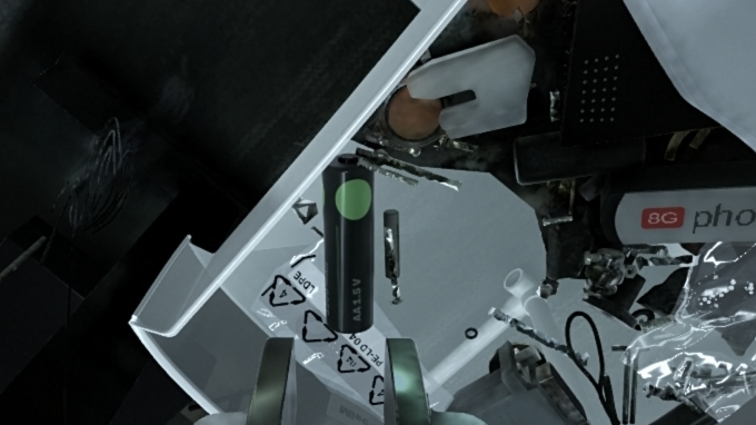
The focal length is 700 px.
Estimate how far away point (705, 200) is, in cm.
16.5
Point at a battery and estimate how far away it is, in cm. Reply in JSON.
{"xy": [348, 266], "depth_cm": 19.1}
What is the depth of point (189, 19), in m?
1.03
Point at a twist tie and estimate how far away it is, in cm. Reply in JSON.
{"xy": [602, 383], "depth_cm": 21.2}
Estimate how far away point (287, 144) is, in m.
1.11
